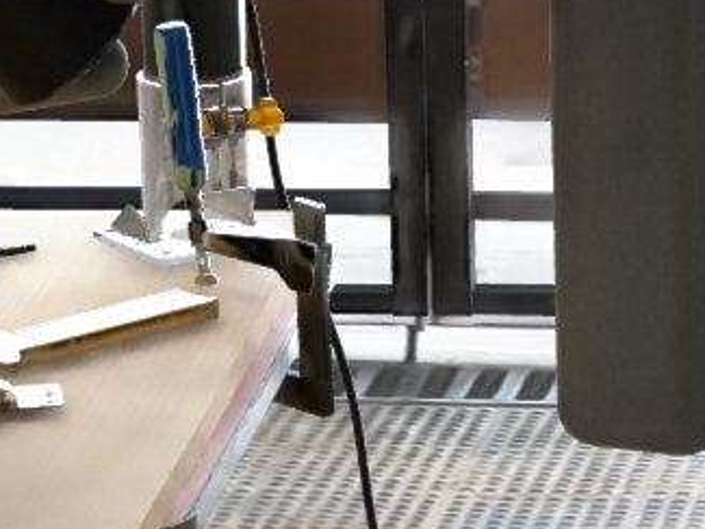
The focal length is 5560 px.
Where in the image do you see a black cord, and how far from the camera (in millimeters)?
[354, 421], 3706 millimeters

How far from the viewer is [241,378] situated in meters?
3.234

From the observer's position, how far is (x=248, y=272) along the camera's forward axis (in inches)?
133.68

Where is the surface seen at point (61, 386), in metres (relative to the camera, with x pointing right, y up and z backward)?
(-0.166, -0.070, -3.165)

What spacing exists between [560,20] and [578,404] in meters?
0.209

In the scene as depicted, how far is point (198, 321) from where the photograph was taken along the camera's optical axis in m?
3.278

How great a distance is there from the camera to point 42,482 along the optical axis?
298.8 cm

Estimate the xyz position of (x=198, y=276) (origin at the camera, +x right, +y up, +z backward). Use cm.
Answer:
(-9.3, -0.7, -337.1)

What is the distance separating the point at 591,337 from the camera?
2960 millimetres

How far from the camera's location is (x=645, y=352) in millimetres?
2947

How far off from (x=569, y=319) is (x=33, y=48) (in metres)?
0.360

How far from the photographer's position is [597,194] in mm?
2937

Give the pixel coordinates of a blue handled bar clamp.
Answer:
(313,380)

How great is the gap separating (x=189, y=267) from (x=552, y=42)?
531 mm

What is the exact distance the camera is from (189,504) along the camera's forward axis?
3003 mm
